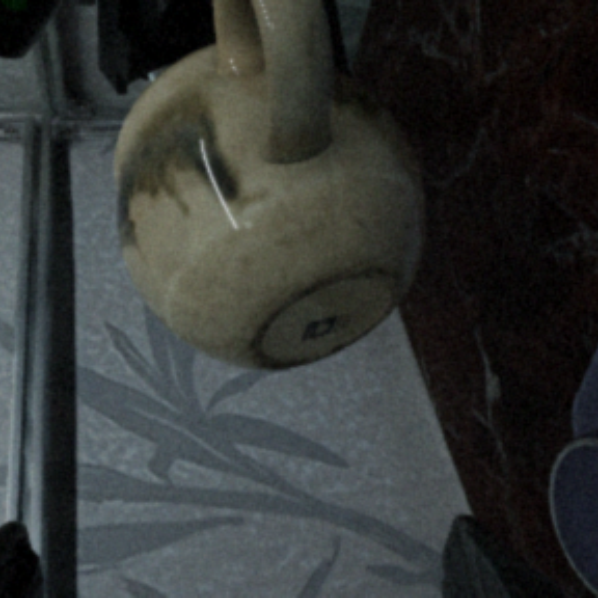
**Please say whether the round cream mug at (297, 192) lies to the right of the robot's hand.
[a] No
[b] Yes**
[b] Yes

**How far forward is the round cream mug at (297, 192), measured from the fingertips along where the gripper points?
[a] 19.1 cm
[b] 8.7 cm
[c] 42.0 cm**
[b] 8.7 cm

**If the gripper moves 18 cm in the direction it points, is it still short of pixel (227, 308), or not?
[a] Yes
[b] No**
[b] No

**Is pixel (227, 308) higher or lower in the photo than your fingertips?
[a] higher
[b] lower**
[a] higher

